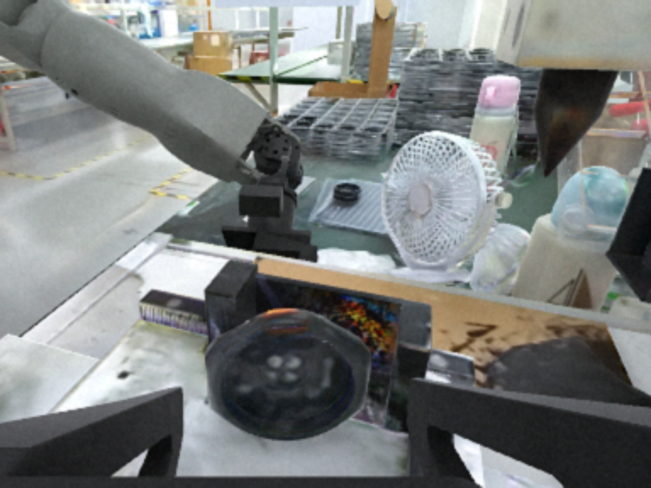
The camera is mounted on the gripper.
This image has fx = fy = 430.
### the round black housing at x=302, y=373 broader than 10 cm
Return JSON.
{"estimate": false}

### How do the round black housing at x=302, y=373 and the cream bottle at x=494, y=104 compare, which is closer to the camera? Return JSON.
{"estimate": "round black housing"}

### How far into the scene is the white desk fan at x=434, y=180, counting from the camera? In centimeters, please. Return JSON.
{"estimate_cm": 47.9}

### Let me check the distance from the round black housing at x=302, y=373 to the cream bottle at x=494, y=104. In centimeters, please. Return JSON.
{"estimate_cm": 80.8}

